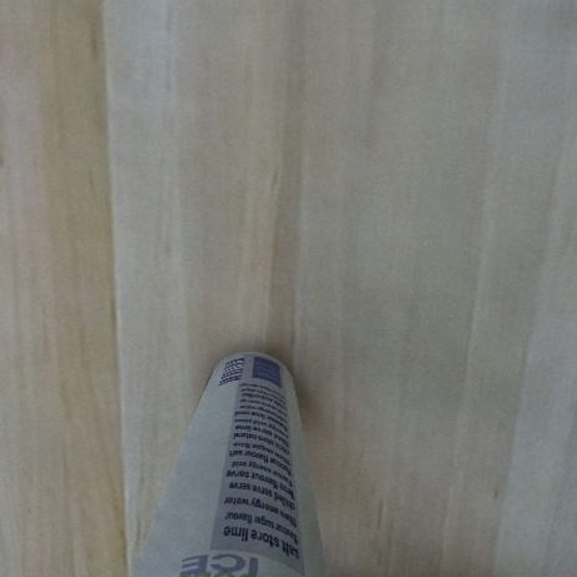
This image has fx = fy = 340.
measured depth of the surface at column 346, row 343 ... 19.6 centimeters.
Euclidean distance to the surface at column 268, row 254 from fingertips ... 13.0 centimeters.
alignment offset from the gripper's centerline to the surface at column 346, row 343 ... 4.5 centimeters right, 3.0 centimeters up.
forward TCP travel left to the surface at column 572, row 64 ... 10.3 centimeters.
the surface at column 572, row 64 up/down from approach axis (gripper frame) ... 17.8 centimeters up.
